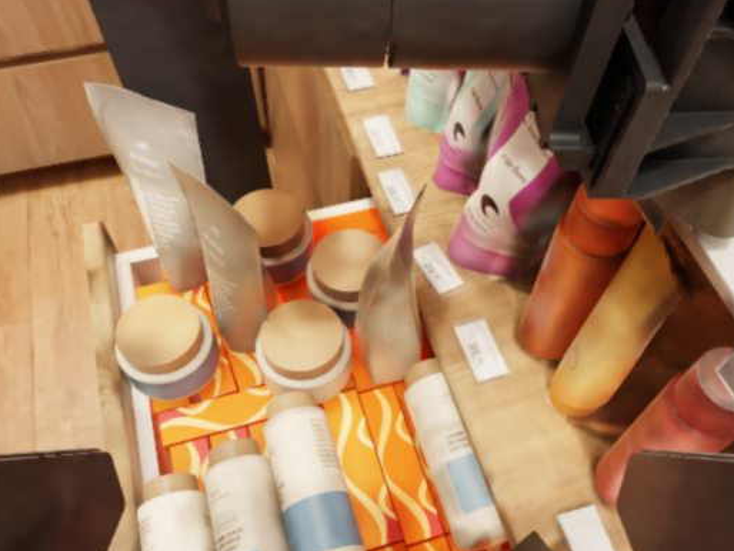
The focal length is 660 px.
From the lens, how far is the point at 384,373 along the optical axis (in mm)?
628

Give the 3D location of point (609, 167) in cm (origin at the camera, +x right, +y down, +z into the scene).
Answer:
(8.0, -3.5, 22.0)

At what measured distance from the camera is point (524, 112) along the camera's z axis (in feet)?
1.746

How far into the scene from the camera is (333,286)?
24.87 inches

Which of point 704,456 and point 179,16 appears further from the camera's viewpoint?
point 179,16

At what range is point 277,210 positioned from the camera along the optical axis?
686 millimetres

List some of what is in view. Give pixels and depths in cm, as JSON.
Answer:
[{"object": "grey pouch", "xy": [224, 260], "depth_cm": 54.8}, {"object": "round jar", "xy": [334, 378], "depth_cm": 60.3}]

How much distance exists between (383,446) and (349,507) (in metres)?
0.087

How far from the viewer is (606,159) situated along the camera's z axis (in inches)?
8.88

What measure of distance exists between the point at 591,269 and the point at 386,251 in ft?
0.495

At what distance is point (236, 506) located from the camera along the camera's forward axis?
1.710 ft

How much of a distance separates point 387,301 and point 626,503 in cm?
43.3

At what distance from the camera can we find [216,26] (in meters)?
0.728

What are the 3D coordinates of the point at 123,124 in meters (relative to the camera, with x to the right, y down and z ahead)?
(-0.206, -0.127, 0.579)

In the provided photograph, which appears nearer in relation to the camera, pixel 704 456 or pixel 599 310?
pixel 704 456

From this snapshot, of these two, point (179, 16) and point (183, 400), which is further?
point (179, 16)

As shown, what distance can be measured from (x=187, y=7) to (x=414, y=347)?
41.6 centimetres

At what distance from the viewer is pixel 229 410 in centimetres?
63.1
